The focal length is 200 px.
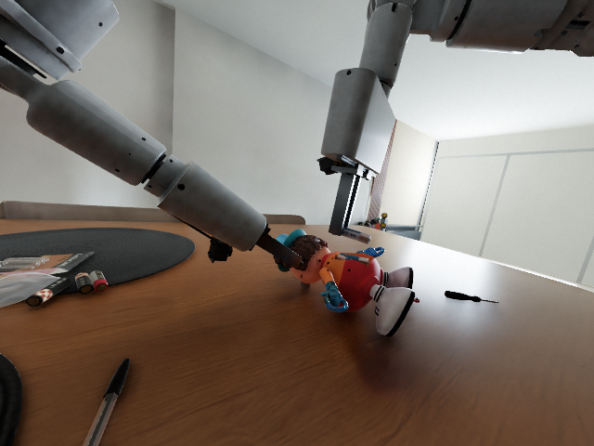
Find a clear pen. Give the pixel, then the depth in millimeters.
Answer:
[98,426], 134 millimeters

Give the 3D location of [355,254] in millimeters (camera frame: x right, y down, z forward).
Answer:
(98, 52, 341)

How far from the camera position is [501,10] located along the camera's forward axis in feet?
0.80

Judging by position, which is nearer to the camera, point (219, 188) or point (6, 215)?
point (219, 188)

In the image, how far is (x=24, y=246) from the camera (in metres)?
0.39

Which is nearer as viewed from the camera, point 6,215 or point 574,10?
point 574,10

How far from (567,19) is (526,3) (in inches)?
2.64

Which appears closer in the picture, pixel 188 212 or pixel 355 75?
pixel 188 212

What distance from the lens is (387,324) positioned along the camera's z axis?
0.25 metres

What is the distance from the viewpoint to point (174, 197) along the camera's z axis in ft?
0.51

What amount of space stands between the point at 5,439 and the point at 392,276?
377mm

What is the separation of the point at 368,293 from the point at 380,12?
0.35 meters

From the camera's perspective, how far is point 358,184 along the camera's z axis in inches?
12.14

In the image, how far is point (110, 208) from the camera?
0.73 m

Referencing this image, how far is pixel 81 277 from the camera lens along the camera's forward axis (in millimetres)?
289

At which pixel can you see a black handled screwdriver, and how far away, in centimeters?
(455,294), 40.3 centimeters

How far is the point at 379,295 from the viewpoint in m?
0.27

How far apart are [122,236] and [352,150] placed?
601 millimetres

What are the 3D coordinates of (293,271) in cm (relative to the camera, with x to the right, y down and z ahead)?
(-0.6, 8.4, 34.9)
